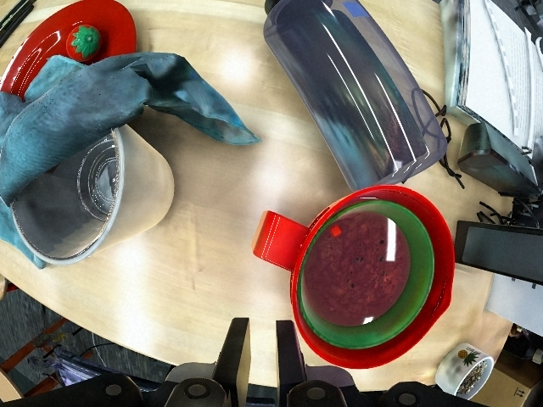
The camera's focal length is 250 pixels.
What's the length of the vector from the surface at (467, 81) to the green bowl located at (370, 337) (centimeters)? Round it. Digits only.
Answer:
30
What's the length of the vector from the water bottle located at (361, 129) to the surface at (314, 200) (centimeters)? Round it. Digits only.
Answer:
9
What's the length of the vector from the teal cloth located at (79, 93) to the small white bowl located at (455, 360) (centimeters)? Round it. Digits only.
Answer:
45
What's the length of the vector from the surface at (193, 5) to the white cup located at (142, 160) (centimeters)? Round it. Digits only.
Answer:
23
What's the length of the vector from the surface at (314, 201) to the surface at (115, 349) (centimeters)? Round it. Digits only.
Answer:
159
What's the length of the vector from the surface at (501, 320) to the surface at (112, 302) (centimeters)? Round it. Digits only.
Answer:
57
